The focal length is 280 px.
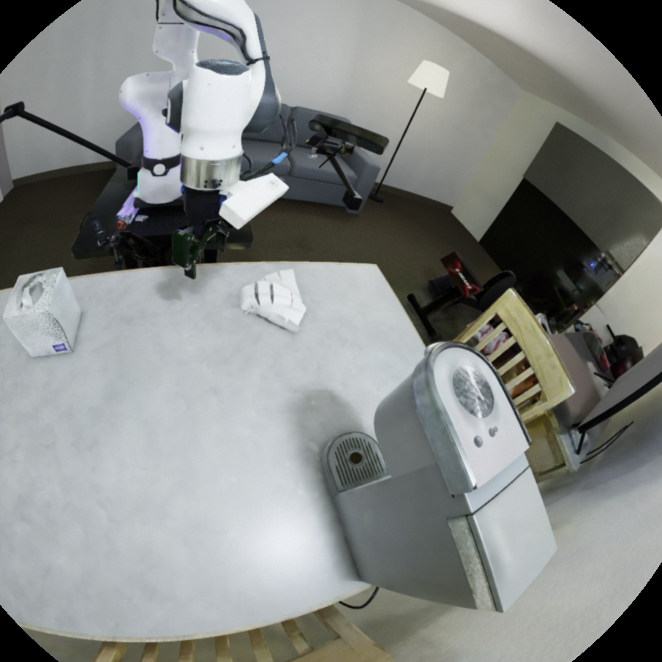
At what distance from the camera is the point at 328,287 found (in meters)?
0.73

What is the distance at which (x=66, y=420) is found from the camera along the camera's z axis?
1.041 ft

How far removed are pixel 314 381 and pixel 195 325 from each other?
26.5 cm

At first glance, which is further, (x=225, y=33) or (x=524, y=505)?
(x=225, y=33)

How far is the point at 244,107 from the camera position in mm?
263

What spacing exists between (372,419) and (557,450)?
2.996ft

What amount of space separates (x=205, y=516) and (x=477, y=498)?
37.1cm

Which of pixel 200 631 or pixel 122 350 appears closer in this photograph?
pixel 200 631

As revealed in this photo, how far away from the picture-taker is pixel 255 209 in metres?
0.34

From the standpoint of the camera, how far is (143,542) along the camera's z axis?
0.27m

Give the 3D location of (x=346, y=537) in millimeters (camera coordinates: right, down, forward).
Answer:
(30, 337, 380)

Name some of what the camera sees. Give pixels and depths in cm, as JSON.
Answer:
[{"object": "chair", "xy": [527, 322], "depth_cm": 80.8}, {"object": "white tissue", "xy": [290, 293], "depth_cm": 60.5}, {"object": "tissue box", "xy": [38, 325], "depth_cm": 30.1}, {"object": "gray coffee maker", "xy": [453, 478], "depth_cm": 19.5}]

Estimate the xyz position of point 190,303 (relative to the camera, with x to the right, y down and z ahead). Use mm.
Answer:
(-300, -60, 556)

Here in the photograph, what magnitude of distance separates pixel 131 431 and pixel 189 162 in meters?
0.42

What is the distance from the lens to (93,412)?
35.1cm

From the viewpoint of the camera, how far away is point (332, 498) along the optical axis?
41.6cm

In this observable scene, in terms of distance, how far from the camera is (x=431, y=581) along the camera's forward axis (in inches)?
8.00

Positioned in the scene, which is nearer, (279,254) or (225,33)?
(225,33)
